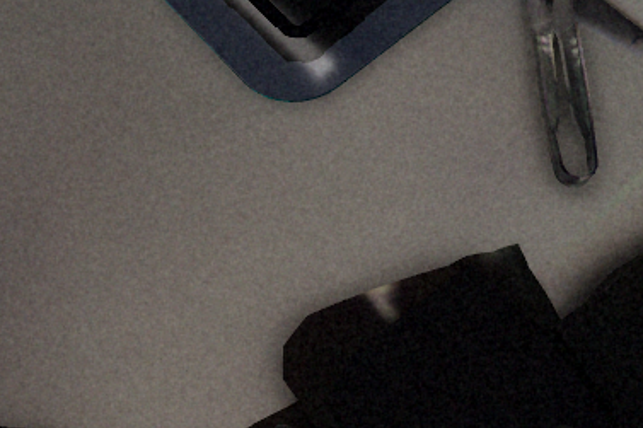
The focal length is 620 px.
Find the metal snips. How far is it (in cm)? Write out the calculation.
Pixel: (570, 45)
Edges: (535, 75), (584, 69)
Apparent size = sqrt((584 - 535)**2 + (75 - 69)**2) = 49 px
Real size ~ 2.0 cm
Depth = focal length * real size / apparent size = 620 * 2.0 / 49 = 25.3 cm
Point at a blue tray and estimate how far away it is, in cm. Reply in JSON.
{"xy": [277, 67], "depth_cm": 26.6}
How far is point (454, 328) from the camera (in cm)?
22.3
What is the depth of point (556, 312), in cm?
23.5
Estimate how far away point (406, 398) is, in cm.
21.4
